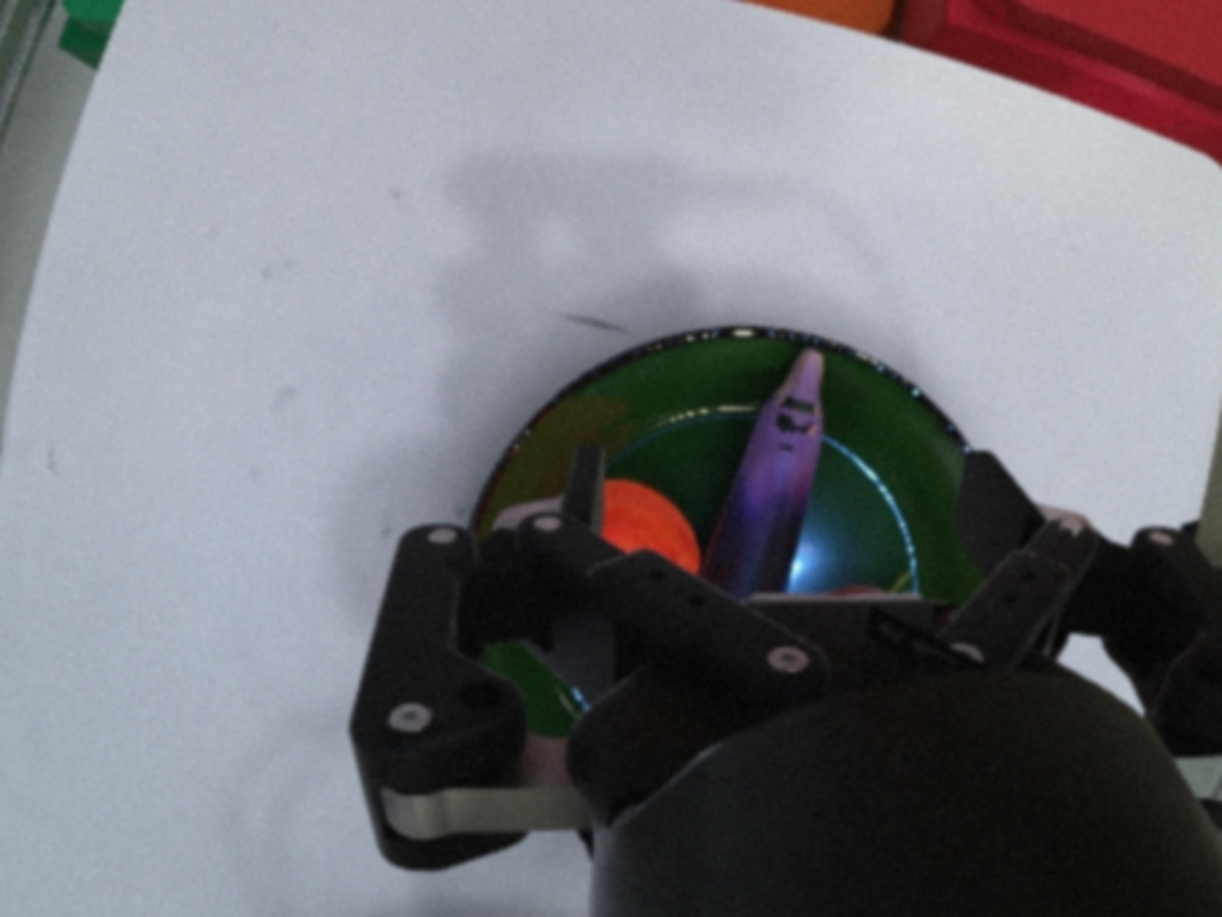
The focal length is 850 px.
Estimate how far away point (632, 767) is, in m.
0.098
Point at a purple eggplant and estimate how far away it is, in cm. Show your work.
Position in the image: (783, 449)
Opposite edges: (742, 463), (811, 486)
Span in pixels = √((811 - 742)² + (486 - 463)²) = 73 px
Real span ≈ 2.8 cm
Distance from the camera = focal length · real span / span in pixels = 850 · 2.8 / 73 = 32.6 cm
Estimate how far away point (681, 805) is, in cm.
7.6
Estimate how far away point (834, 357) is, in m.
0.323
